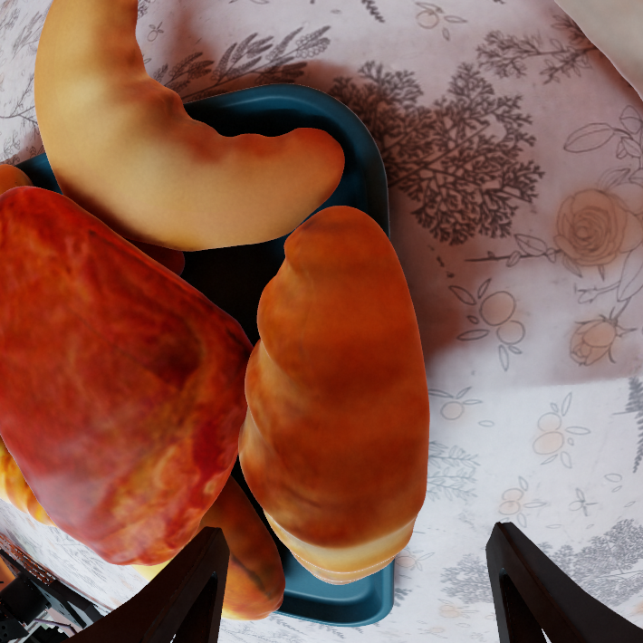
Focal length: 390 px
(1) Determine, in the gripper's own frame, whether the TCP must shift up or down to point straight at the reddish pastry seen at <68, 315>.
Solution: up
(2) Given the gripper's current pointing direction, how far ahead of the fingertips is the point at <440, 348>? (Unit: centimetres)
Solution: 5.7 cm
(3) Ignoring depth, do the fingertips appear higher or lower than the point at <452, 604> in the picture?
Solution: higher
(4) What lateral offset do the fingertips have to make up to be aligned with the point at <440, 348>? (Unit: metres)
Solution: right by 0.029 m
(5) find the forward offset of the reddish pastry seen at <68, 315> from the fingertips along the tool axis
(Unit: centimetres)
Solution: 2.0 cm
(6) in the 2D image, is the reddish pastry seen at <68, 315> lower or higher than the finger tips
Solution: higher
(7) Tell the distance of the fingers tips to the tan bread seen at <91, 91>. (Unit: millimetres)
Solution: 151 mm
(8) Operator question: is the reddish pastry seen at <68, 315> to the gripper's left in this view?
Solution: yes
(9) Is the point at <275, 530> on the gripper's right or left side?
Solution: left
